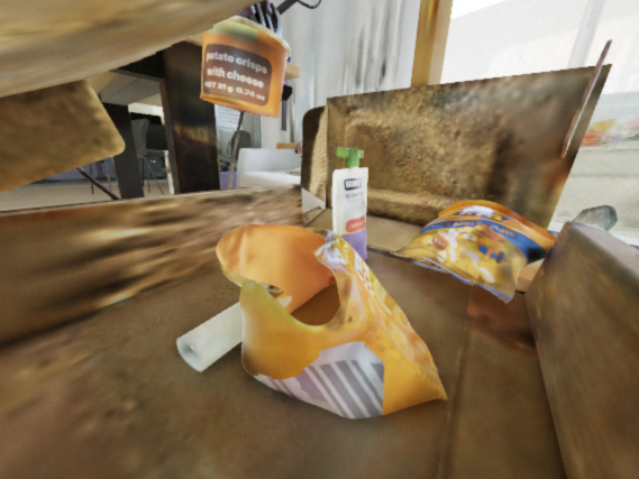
**From this vantage point, how far off is the surface at (x=339, y=458)?
[A] 5 centimetres [B] 10 centimetres**
[B] 10 centimetres

**How far is the white cylinder located at (x=218, y=339) from me, looking through this camera?
[A] 14 centimetres [B] 24 centimetres [C] 8 centimetres**
[A] 14 centimetres

**Which is the more faraway one, the surface at (x=614, y=249) or the surface at (x=335, y=184)?
[A] the surface at (x=335, y=184) [B] the surface at (x=614, y=249)**
[A] the surface at (x=335, y=184)

**which one is more distant the surface at (x=622, y=367) or the surface at (x=572, y=236)
[A] the surface at (x=622, y=367) [B] the surface at (x=572, y=236)**
[B] the surface at (x=572, y=236)

**What is the depth value of the surface at (x=234, y=48)?
[A] 194 centimetres [B] 19 centimetres [C] 41 centimetres [D] 89 centimetres**
[B] 19 centimetres

**What depth would a depth sensor at the camera report for the orange snack bag located at (x=400, y=375)?
[A] 3 centimetres [B] 12 centimetres [C] 6 centimetres [D] 23 centimetres**
[B] 12 centimetres

**Estimate the distance from the camera to the surface at (x=207, y=462).
[A] 10 centimetres [B] 3 centimetres [C] 5 centimetres**
[A] 10 centimetres

